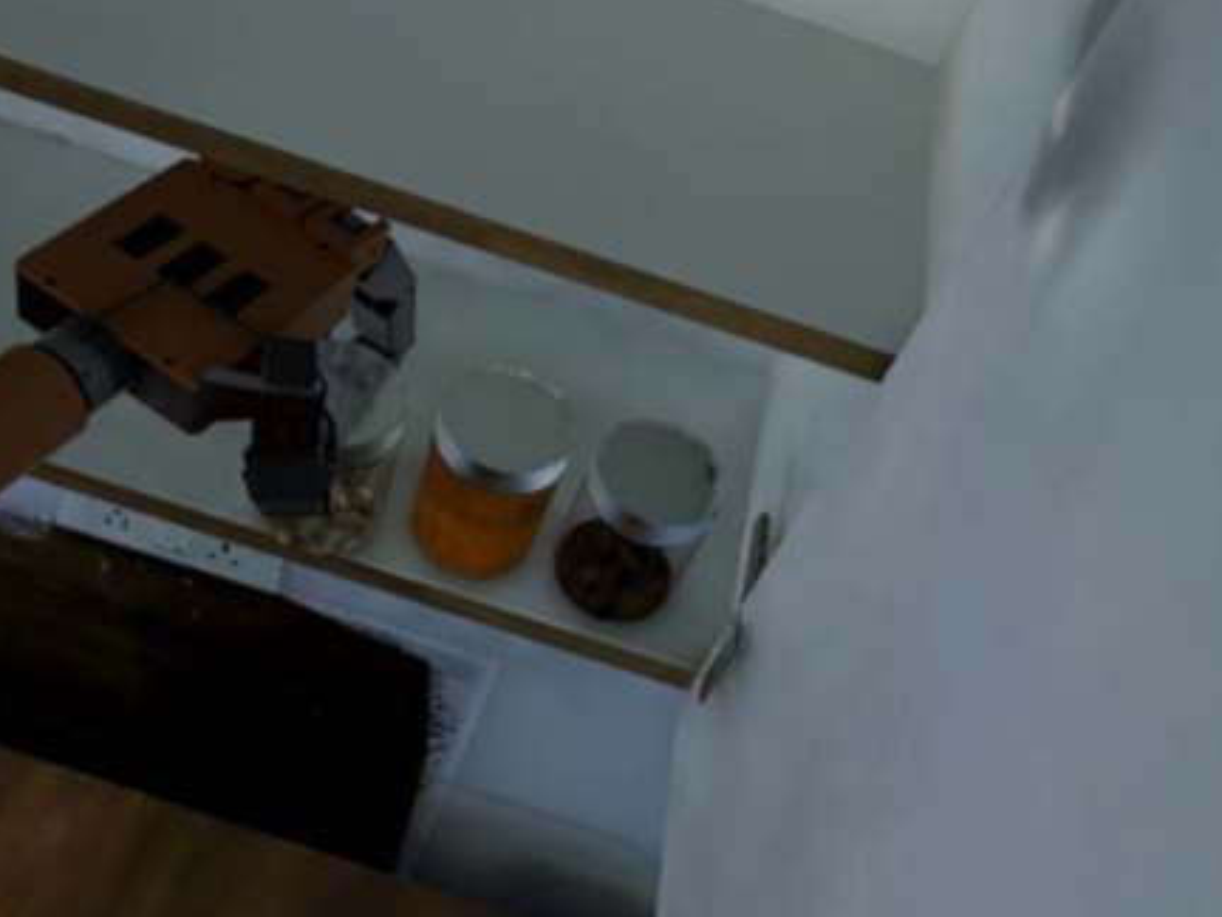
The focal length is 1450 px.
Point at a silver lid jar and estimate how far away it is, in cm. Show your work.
Position in the image: (640, 581)
Edge pixels: (560, 533), (675, 591)
Span in pixels = √((675 − 560)² + (591 − 533)²) = 129 px
True span ≈ 8.0 cm
Depth = focal length × true span ÷ span in pixels = 1450 × 8.0 ÷ 129 = 89.9 cm
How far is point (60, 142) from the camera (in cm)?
106.9
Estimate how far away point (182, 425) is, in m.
0.69
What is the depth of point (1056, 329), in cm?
51.1
